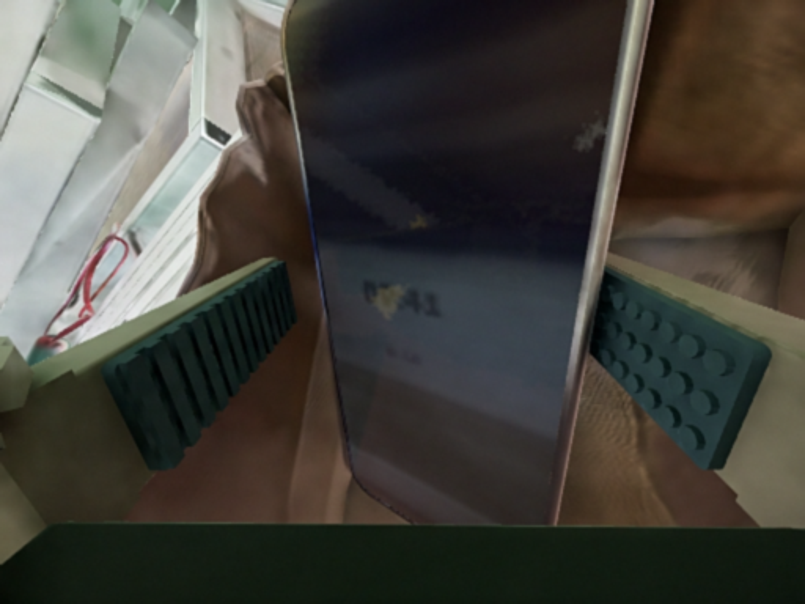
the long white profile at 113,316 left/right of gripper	left
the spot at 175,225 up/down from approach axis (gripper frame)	1.5 cm down
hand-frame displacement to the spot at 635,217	7.8 cm right, then 1.5 cm up, then 2.1 cm forward
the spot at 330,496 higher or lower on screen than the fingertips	lower
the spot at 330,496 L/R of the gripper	left
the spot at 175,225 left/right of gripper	left
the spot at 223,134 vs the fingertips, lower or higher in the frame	higher
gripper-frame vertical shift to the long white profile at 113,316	11.3 cm down
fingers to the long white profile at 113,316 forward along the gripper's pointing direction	19.4 cm
